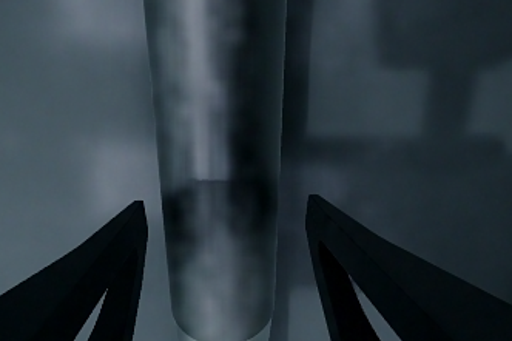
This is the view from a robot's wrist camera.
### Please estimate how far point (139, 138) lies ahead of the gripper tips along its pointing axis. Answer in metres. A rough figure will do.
0.03 m

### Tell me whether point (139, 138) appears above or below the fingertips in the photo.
Above

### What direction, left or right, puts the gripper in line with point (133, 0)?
Left

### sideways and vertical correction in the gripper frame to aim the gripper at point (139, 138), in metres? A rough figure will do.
Left by 0.03 m and up by 0.01 m

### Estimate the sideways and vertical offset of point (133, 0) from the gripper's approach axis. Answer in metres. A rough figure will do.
Left by 0.03 m and up by 0.06 m

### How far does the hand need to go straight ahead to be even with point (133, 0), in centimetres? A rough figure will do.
4 cm

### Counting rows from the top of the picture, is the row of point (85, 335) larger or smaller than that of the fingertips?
Larger

